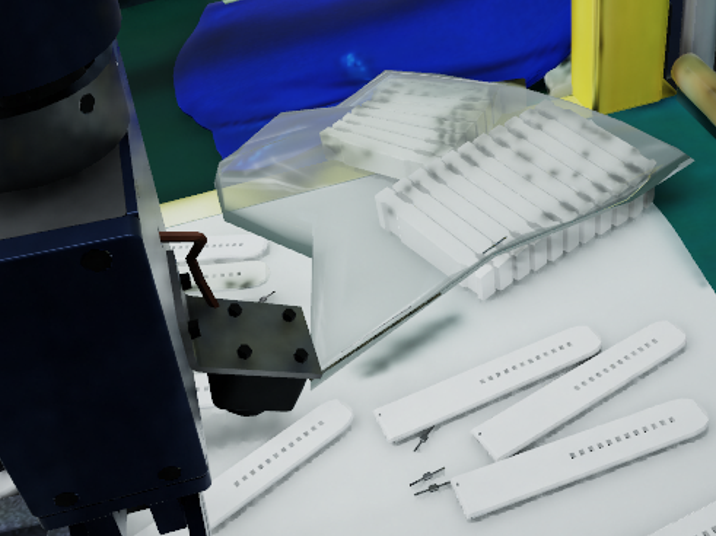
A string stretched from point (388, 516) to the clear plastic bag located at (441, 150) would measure 220 mm.
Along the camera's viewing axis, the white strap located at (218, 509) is 385 mm out.
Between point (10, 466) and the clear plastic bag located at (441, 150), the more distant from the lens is the clear plastic bag located at (441, 150).
